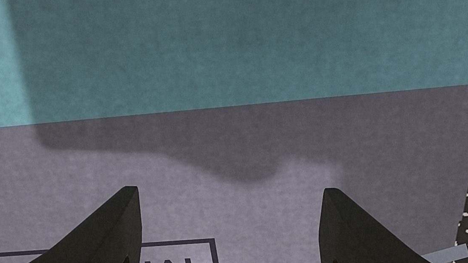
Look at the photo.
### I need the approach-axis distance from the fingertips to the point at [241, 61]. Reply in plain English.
To be level with the point at [241, 61], the gripper must still advance 75 mm.

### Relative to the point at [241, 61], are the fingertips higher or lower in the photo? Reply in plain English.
In the photo, the fingertips appear lower than the point at [241, 61].

